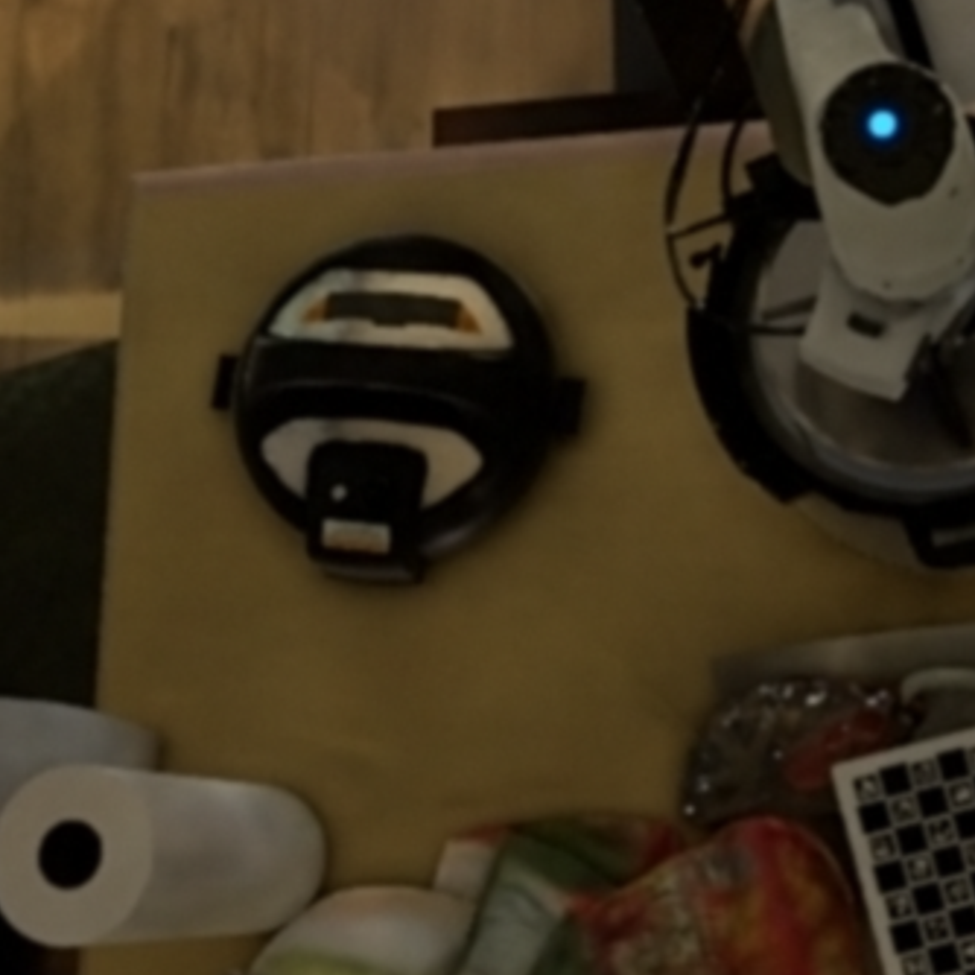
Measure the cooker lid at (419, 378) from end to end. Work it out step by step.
Physical size: about 25.3 cm
Edges: (266, 502), (529, 291)
Size in the image = sqrt((529 - 266)^2 + (502 - 291)^2) = 337 px
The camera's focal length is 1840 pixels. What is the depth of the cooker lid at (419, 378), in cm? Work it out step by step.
Depth = focal length * physical size / size in the image = 1840 * 25.3 / 337 = 138.1 cm
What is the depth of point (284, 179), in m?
1.486
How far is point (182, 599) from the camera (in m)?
1.417
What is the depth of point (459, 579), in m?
1.383
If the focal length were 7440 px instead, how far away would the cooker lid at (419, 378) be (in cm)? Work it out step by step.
Depth = focal length * physical size / size in the image = 7440 * 25.3 / 337 = 558.6 cm
